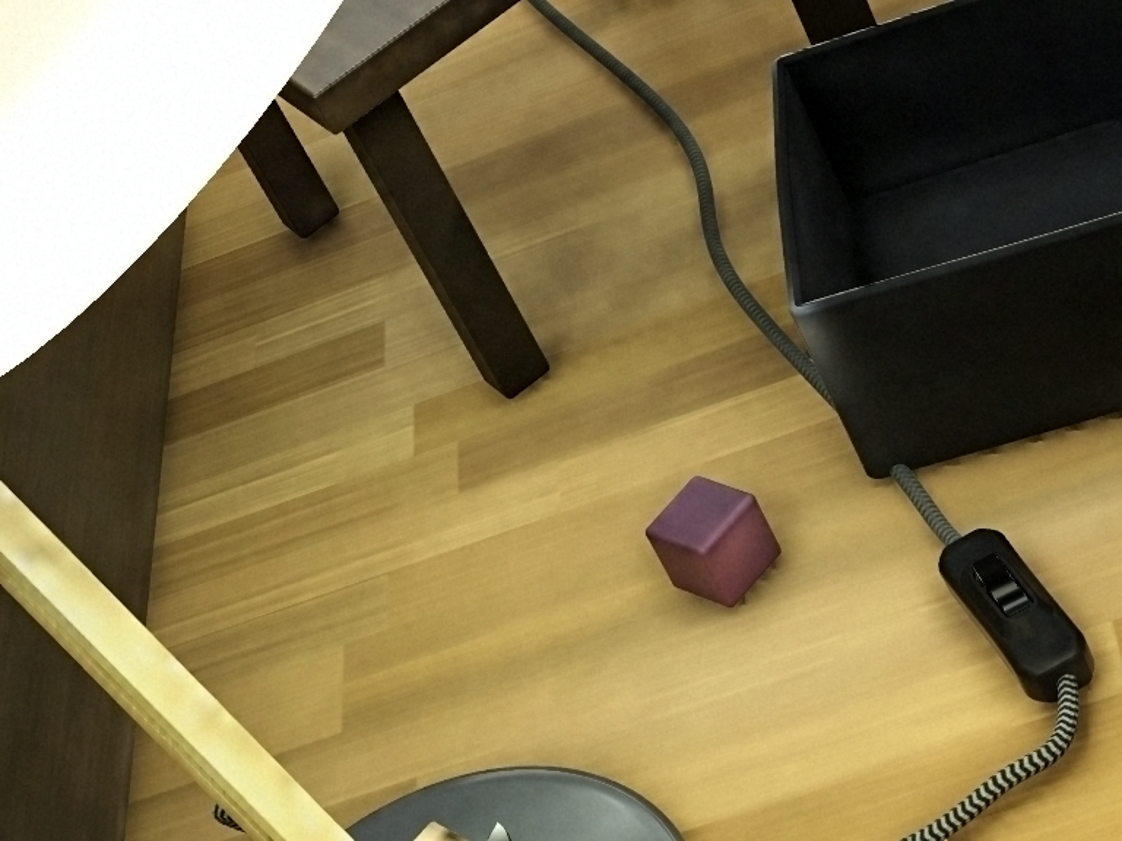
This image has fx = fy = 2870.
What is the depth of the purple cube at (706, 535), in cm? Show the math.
Physical size ~ 3.5 cm
Endpoints: (669, 502), (757, 579)
Size in pixels = sqrt((757 - 669)**2 + (579 - 502)**2) = 117 px
Depth = focal length * physical size / size in pixels = 2870 * 3.5 / 117 = 85.9 cm
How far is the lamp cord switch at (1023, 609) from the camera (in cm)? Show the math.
Physical size ~ 2.1 cm
Endpoints: (986, 638), (1048, 591)
Size in pixels = sqrt((1048 - 986)**2 + (638 - 591)**2) = 78 px
Depth = focal length * physical size / size in pixels = 2870 * 2.1 / 78 = 77.3 cm
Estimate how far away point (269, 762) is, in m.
0.684
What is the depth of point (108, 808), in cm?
87.8
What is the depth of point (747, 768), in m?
0.798
